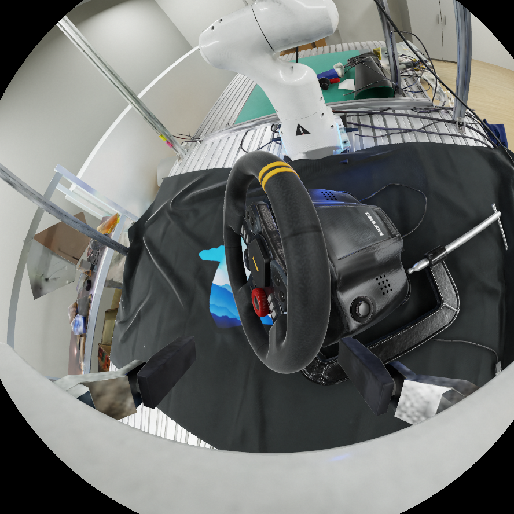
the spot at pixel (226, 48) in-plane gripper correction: 0.070 metres left, 0.392 metres up
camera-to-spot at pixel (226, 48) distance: 0.236 metres
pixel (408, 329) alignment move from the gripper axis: 0.220 metres right, 0.054 metres down
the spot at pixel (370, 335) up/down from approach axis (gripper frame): 0.072 metres down
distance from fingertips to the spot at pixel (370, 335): 0.281 metres
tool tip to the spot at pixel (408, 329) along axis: 0.156 metres
